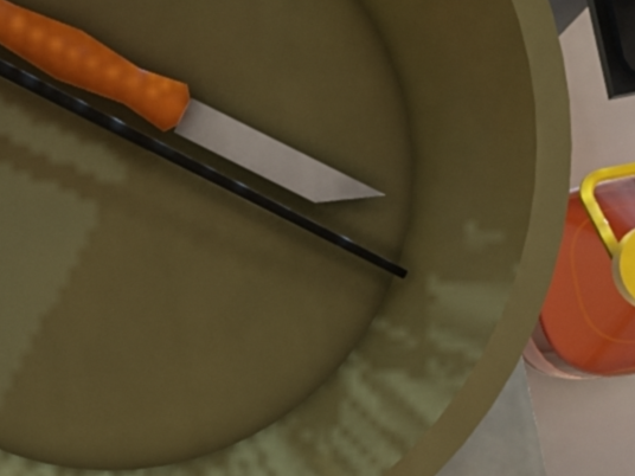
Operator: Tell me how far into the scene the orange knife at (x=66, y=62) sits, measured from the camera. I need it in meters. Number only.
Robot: 0.753
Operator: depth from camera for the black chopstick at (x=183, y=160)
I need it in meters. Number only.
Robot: 0.750
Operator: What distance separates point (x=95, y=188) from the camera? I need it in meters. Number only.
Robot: 0.767
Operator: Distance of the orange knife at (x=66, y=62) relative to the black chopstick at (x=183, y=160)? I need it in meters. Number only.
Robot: 0.064
